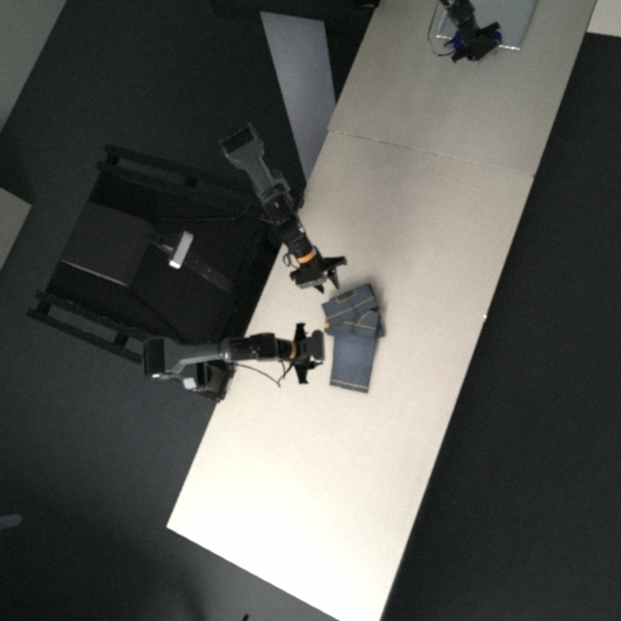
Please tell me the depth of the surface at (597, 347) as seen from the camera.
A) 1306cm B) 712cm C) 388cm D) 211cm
D
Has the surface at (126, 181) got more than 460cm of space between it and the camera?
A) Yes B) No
B
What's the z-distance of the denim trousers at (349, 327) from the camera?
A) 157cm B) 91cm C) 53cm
A
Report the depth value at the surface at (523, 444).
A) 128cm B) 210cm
B
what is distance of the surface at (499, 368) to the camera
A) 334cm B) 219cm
B
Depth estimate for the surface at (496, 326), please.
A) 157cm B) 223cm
B
